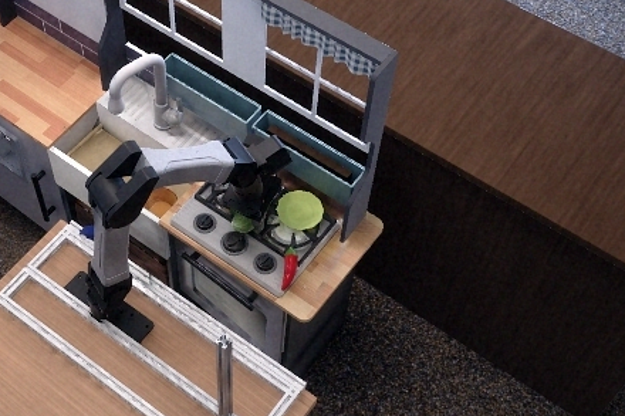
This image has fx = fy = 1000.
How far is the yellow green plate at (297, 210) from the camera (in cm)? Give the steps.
Actual size ≈ 9.6 cm
Opposite edges: (277, 210), (323, 210)
Apparent size = 323 - 277 = 46 px
Depth = focal length × actual size / apparent size = 1000 × 9.6 / 46 = 208.7 cm
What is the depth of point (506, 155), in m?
2.012
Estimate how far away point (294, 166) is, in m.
2.077
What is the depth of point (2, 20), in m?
2.423
